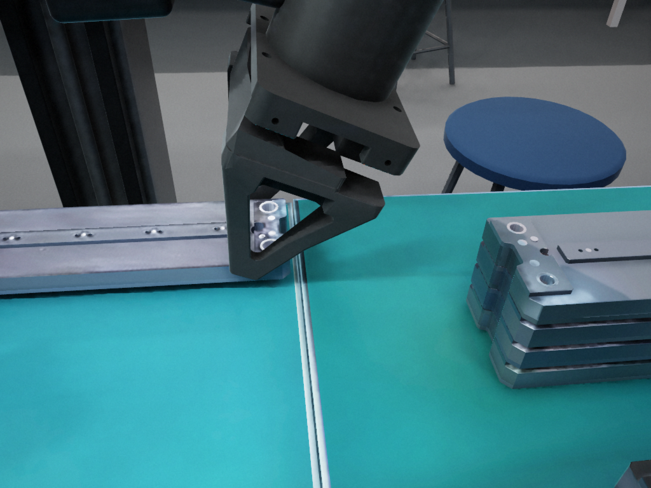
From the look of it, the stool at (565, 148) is 98.9cm from the camera.
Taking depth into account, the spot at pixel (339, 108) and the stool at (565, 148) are 89.7cm apart.
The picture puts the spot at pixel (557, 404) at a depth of 23.1cm.
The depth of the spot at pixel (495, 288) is 24.4cm.
